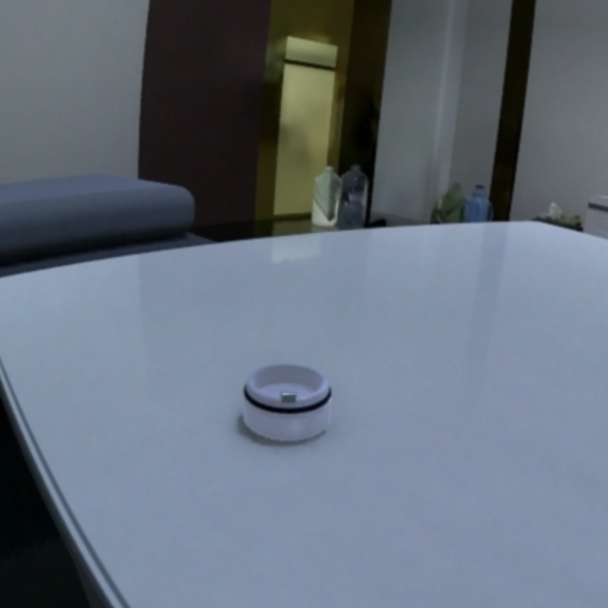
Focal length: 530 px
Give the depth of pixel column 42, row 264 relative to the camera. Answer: Pixel column 42, row 264 sits about 1.046 m away.
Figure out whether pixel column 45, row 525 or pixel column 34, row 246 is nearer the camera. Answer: Pixel column 45, row 525, it seems.
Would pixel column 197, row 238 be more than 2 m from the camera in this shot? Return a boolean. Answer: False
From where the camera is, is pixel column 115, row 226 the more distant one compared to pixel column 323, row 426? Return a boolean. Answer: True
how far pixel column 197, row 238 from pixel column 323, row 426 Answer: Around 1.211 m, point to point.
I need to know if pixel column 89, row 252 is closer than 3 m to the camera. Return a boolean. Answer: True
